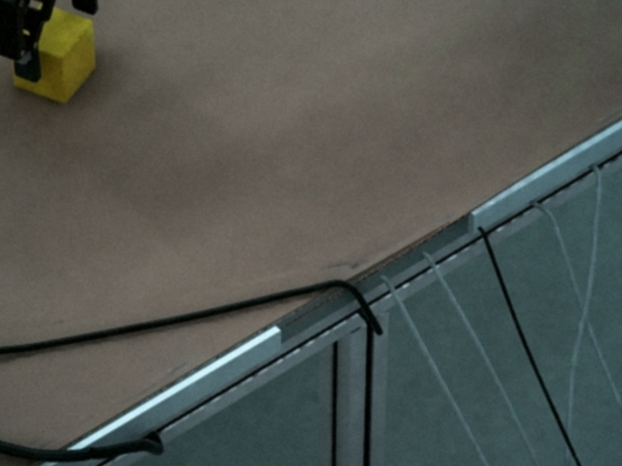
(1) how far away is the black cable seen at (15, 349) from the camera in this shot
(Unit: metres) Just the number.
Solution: 2.11
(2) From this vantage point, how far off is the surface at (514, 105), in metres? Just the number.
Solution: 2.30
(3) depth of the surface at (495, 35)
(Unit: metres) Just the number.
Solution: 2.36
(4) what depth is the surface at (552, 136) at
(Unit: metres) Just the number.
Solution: 2.27
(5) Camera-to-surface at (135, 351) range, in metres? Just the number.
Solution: 2.11
